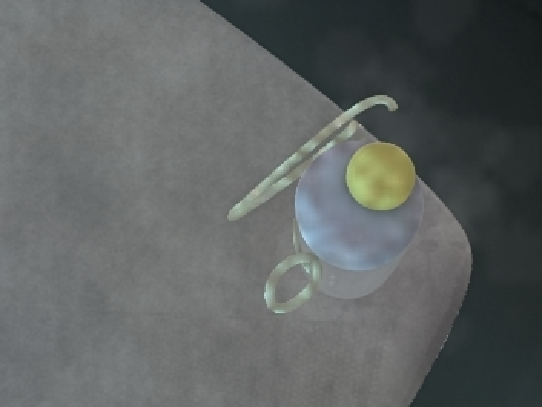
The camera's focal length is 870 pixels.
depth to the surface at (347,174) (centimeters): 50.1
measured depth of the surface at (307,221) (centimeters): 50.7
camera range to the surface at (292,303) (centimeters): 51.4
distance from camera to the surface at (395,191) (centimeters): 49.1
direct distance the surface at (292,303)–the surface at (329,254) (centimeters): 3.7
